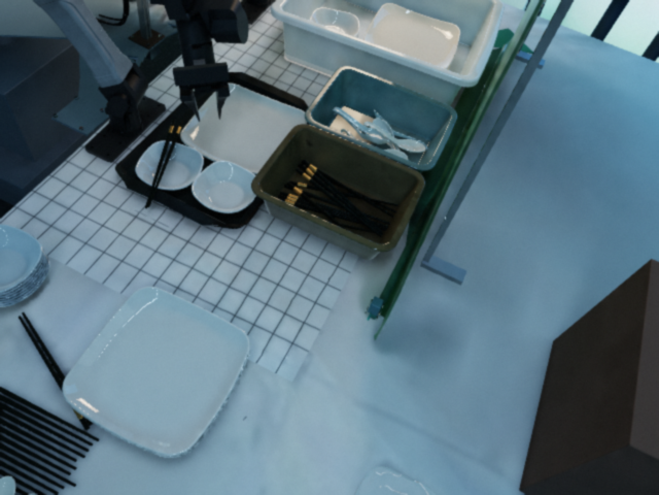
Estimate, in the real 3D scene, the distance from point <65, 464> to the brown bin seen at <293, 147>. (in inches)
about 27.9 inches
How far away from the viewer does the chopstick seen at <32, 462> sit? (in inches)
about 31.0 inches
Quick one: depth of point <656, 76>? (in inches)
about 62.9 inches
